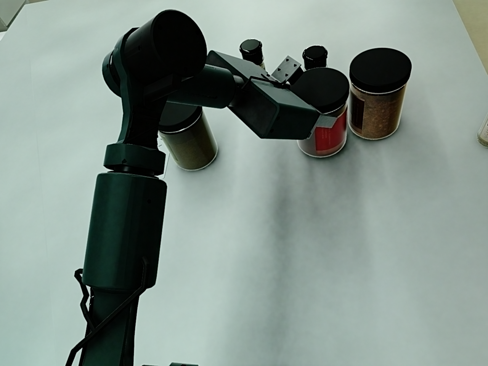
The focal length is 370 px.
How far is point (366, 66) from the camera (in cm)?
53.8
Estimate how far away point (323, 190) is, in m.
0.576
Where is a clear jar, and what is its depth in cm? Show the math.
Location: (375, 108)
Endpoints: (348, 108), (401, 110)
Span in pixels = sqrt((401 - 348)**2 + (110 - 108)**2) = 53 px
Real span ~ 8.0 cm
Depth = focal length * real span / span in pixels = 370 * 8.0 / 53 = 55.8 cm
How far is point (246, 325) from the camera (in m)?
0.482
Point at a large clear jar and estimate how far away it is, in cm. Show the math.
Location: (191, 151)
Endpoints: (170, 154), (212, 132)
Span in pixels = sqrt((212 - 170)**2 + (154 - 132)**2) = 47 px
Real span ~ 8.0 cm
Depth = focal length * real span / span in pixels = 370 * 8.0 / 47 = 63.0 cm
